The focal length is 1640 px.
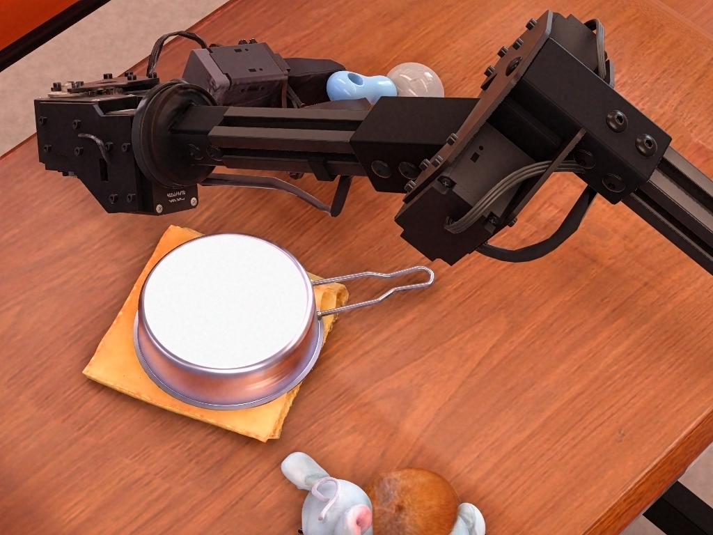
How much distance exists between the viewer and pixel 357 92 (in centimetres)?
89.1

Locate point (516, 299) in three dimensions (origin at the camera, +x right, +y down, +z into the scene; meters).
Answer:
(0.085, 0.017, 0.869)

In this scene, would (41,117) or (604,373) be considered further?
(604,373)

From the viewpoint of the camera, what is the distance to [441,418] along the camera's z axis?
826mm

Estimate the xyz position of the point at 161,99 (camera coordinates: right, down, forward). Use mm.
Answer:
(-88, -76, 743)

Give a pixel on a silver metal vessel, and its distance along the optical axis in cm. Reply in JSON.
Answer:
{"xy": [234, 317], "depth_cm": 82.0}

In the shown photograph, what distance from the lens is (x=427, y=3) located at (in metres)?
0.998

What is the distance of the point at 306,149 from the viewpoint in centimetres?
69.5

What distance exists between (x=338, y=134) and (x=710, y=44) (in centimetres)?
37.9

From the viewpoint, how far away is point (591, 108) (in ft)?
1.952

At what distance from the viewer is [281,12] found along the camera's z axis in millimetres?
993

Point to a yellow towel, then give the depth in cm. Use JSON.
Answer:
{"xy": [131, 378], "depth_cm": 83.1}

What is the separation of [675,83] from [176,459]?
375 mm

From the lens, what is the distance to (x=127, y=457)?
2.661ft

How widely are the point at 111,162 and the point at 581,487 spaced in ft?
0.908

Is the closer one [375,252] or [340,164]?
[340,164]

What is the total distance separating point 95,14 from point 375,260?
107.0 centimetres

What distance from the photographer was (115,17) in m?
1.866

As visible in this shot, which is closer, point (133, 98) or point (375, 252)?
point (133, 98)
